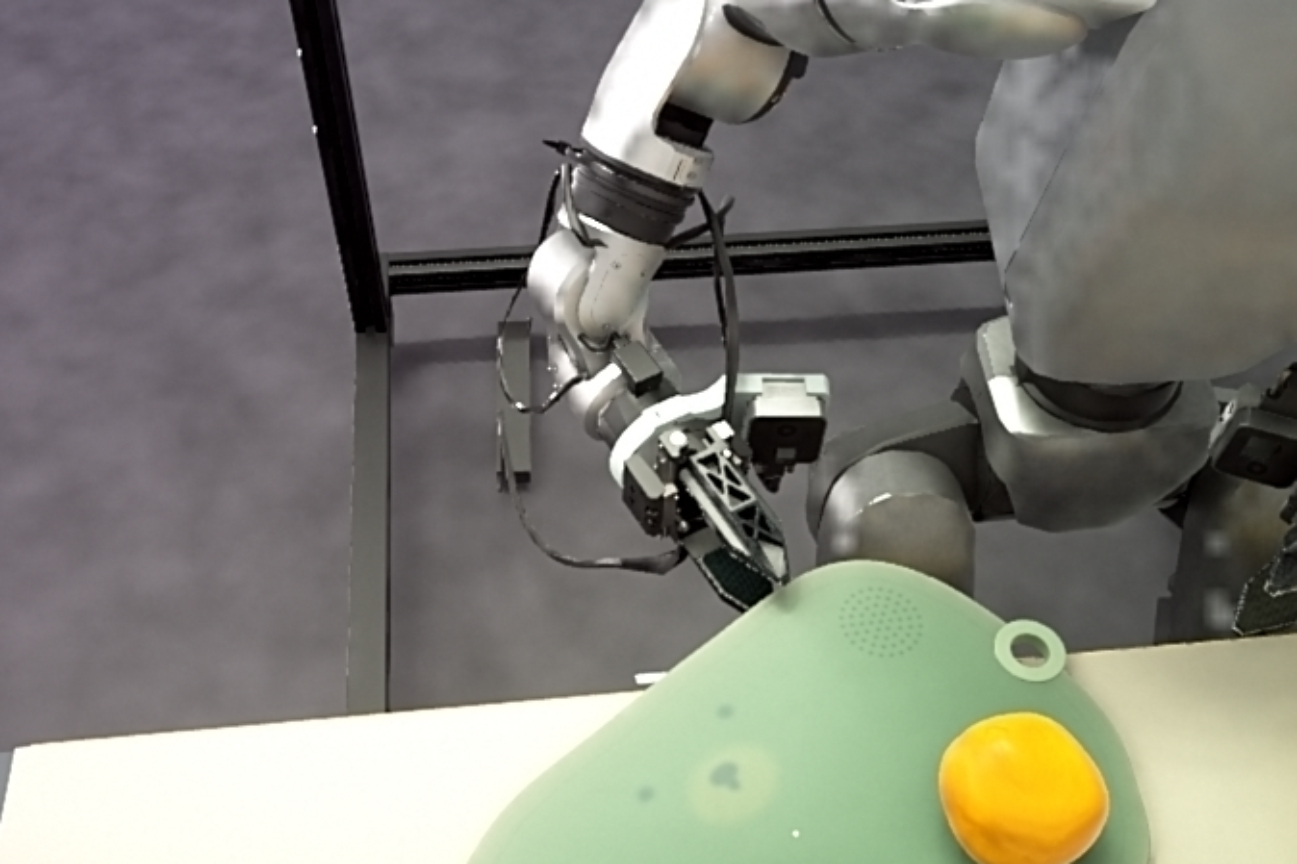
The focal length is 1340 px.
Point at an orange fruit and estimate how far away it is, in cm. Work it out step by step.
Position in the image: (1057, 805)
Endpoints: (975, 725), (1067, 863)
Apparent size = sqrt((1067 - 975)^2 + (863 - 725)^2) = 166 px
Physical size ≈ 6.5 cm
Distance = focal length * physical size / apparent size = 1340 * 6.5 / 166 = 52.5 cm
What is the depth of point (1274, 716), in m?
0.622
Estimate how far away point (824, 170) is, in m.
2.041
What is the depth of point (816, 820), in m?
0.581
